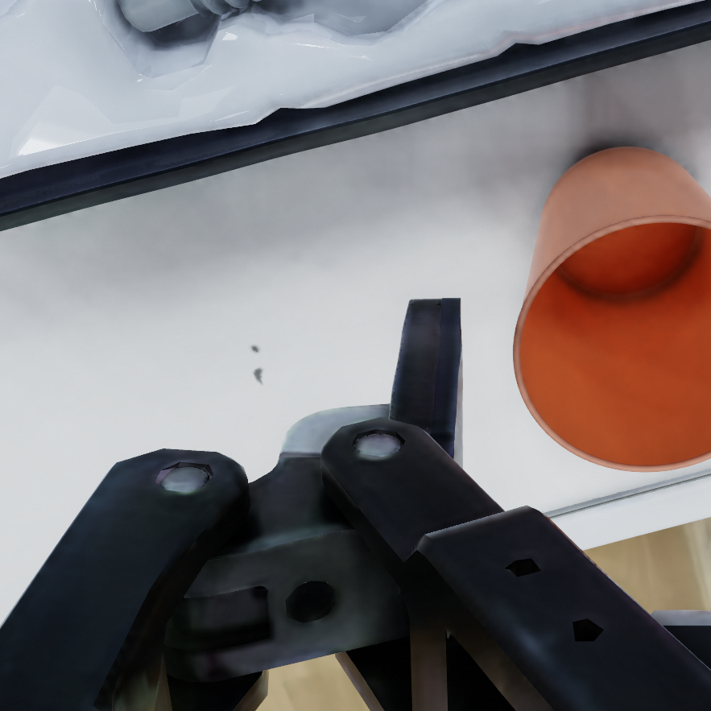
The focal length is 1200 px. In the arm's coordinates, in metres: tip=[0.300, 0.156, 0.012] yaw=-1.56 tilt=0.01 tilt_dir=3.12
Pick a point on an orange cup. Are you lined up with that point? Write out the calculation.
Orange cup: pixel (620, 282)
Going straight down, the gripper lands at: (639, 223)
Error right in the image ≈ -0.003 m
Error up in the image ≈ -0.012 m
Image right, in the arm's axes = (cos(yaw), sin(yaw)) = (cos(-1.56), sin(-1.56)) = (0.011, -1.000)
Image up, in the arm's axes = (-sin(yaw), cos(yaw)) = (1.000, 0.011)
Move = error right × image right + error up × image up = -0.003 × (0.011, -1.000) + (-0.012) × (1.000, 0.011) = (-0.012, 0.003) m
New position = tip + move = (0.300, 0.156) + (-0.012, 0.003) = (0.288, 0.159) m
Distance to move = √((-0.012)² + 0.003²) = 0.012 m
Lined up (within 0.02 m)? 0.012 < 0.02, so yes
